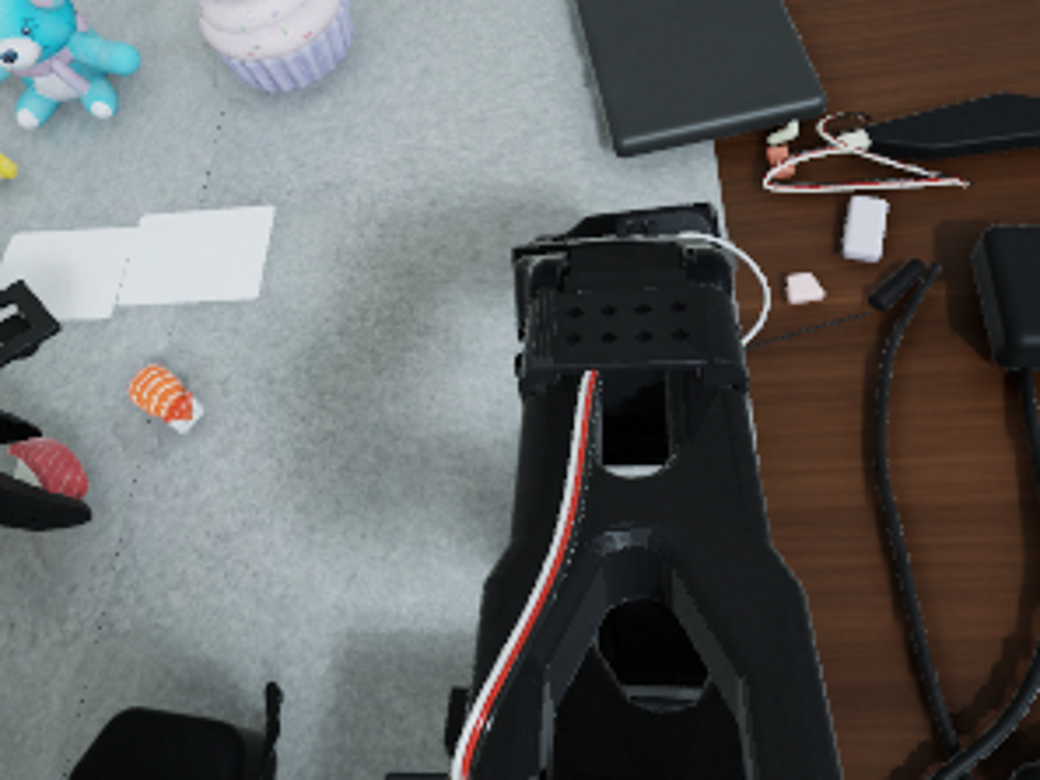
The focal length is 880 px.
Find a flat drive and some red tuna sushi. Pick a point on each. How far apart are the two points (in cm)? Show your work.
Flat drive: at (723, 40), depth ≈ 49.2 cm
Red tuna sushi: at (43, 459), depth ≈ 40.7 cm
Offset across the image ≈ 40.2 cm
Depth offset = 49.2 − 40.7 = 8.5 cm
Distance = √(offset across the image² + depth offset²) = √(40.2² + 8.5²) = 41.1 cm
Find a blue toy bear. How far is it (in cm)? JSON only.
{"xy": [54, 54], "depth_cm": 56.6}
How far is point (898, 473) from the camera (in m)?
0.374
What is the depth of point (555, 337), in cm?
21.2
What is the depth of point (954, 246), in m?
0.422
